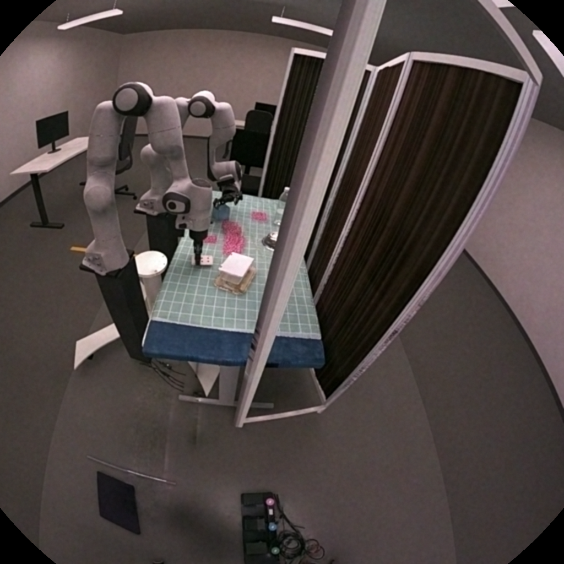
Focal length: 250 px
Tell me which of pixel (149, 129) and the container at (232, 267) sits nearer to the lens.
pixel (149, 129)

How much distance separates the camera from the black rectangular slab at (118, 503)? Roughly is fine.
67 cm

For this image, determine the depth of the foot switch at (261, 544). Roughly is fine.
69 cm

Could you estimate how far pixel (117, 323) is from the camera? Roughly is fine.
106 cm

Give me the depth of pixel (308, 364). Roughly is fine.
78 cm

